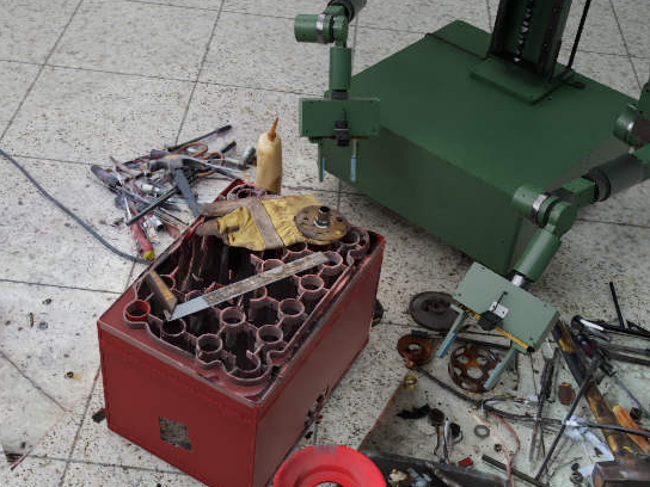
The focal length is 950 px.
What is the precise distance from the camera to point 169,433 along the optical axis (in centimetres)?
161.0

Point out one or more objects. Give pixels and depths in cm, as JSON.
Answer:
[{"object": "hammer", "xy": [618, 478], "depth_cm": 156.9}, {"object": "red ring", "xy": [327, 462], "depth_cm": 137.7}, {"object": "yellow work glove", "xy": [264, 216], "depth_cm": 160.7}, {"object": "rusty holed disc", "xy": [470, 352], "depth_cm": 181.1}]

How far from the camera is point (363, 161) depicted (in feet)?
6.641

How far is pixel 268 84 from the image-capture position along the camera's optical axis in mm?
2482

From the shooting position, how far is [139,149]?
2215 mm

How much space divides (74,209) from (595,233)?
3.776ft

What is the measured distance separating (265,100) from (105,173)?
0.518m

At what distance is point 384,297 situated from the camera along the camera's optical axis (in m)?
1.909

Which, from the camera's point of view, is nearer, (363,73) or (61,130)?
(363,73)

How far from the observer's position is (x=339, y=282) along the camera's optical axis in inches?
60.86

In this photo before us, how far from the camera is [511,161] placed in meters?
1.881

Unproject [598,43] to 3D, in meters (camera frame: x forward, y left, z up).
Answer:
(2.809, -0.808, 0.592)

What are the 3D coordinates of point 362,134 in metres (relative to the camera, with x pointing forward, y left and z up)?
(1.855, -0.074, 0.214)

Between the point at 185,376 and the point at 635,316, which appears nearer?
the point at 185,376

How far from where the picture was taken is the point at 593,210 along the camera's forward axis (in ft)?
7.183

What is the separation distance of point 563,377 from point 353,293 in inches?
19.01

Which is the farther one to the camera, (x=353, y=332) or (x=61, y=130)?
(x=61, y=130)

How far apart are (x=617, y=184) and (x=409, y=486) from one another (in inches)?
23.92
